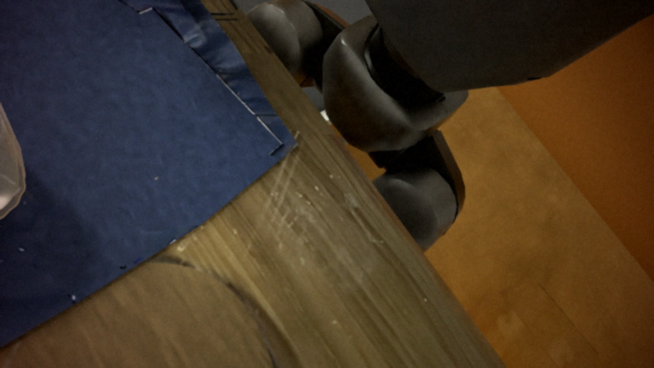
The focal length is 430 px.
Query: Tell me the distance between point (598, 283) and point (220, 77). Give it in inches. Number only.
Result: 59.3
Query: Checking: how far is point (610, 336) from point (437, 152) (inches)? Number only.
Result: 51.1
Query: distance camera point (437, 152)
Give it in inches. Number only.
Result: 17.5
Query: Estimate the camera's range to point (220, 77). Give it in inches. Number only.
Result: 13.8
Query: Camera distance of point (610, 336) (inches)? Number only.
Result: 53.1
